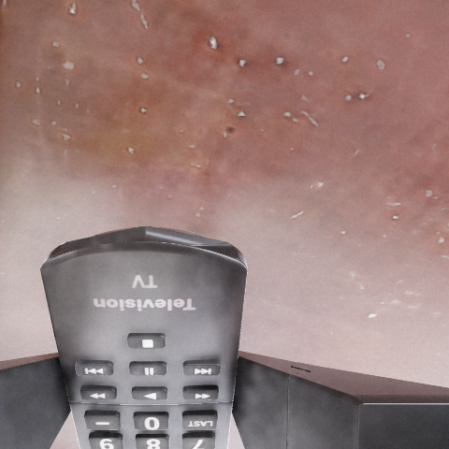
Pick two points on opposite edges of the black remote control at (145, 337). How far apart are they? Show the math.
Actual span ≈ 4.9 cm
Endpoints: (54, 337), (240, 337)
Span in the image = 240 − 54 = 186 px
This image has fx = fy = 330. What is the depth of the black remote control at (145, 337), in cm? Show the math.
Distance = focal length × actual span / span in the image = 330 × 4.9 / 186 = 8.7 cm
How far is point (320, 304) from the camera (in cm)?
15.8
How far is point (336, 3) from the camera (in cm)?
10.5
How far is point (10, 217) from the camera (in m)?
0.138
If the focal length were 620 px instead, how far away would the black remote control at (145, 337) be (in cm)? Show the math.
Distance = focal length × actual span / span in the image = 620 × 4.9 / 186 = 16.3 cm
